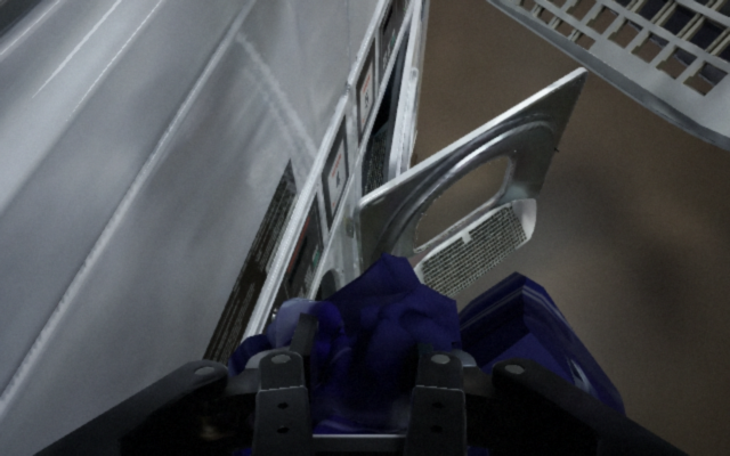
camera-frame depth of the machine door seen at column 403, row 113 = 104.3 cm
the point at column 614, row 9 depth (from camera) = 17.3 cm
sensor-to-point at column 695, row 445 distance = 154.4 cm
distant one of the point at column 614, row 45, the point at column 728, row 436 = The point at column 728, row 436
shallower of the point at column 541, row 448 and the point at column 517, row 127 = The point at column 541, row 448
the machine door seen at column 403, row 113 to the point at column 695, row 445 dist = 129.6 cm
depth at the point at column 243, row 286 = 50.6 cm
